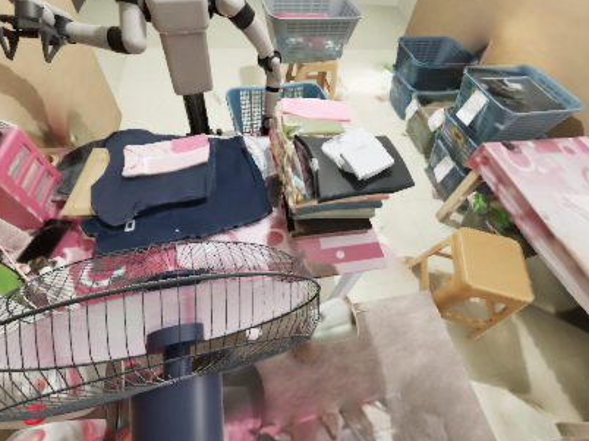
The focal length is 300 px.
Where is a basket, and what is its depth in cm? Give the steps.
Location: (318, 47)
Edges: (266, 27), (356, 27)
Span in pixels = 356 - 266 = 90 px
Physical span ≈ 57.0 cm
Distance from the camera = focal length * physical span / span in pixels = 300 * 57.0 / 90 = 190.0 cm
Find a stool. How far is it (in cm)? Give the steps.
Location: (485, 273)
Edges: (435, 304), (521, 248)
Span in pixels = sqrt((521 - 435)^2 + (304 - 248)^2) = 103 px
Physical span ≈ 44.2 cm
Distance from the camera = focal length * physical span / span in pixels = 300 * 44.2 / 103 = 128.7 cm
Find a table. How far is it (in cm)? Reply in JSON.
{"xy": [588, 270], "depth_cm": 109.1}
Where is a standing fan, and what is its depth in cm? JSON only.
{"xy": [194, 397], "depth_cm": 38.3}
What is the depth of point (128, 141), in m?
1.141
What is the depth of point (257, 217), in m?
1.044
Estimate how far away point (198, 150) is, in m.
1.132
